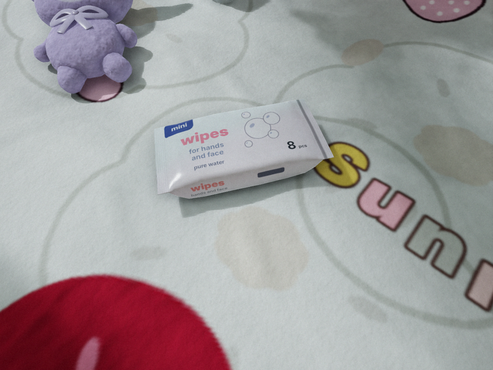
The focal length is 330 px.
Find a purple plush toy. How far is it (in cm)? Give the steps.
Position in the image: (82, 47)
Edges: (36, 46), (133, 46)
Apparent span = 133 - 36 = 97 px
True span ≈ 6.4 cm
Distance from the camera = focal length * true span / apparent span = 330 * 6.4 / 97 = 21.8 cm
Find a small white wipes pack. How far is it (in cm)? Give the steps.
Position in the image: (232, 140)
Edges: (156, 166), (321, 131)
Apparent span = sqrt((321 - 156)^2 + (166 - 131)^2) = 169 px
True span ≈ 8.9 cm
Distance from the camera = focal length * true span / apparent span = 330 * 8.9 / 169 = 17.4 cm
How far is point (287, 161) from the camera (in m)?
0.17
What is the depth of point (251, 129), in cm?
17.9
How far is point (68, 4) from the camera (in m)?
0.24
